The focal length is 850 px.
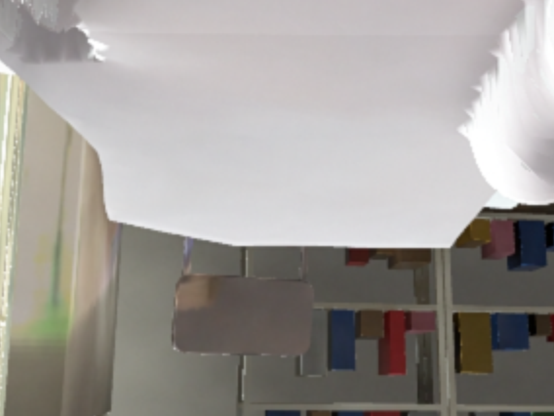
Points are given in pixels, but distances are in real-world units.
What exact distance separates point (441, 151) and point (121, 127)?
0.042 m

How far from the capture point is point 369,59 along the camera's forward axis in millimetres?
90

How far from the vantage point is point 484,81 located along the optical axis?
0.093 m

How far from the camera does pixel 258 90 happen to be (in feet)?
0.321

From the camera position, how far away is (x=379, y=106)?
10.0cm

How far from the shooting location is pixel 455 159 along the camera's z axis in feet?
0.381

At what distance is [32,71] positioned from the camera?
0.314 ft

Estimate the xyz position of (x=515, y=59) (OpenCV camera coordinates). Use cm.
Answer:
(2.3, -1.4, 8.2)

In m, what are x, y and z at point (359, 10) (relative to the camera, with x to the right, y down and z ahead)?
(0.008, -0.019, 0.081)

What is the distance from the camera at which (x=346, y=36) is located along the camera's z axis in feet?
0.282

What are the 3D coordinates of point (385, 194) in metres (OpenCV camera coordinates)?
(0.017, -0.002, 0.130)

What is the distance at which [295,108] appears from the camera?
10.1 centimetres

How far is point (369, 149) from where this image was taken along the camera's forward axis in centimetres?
11.2
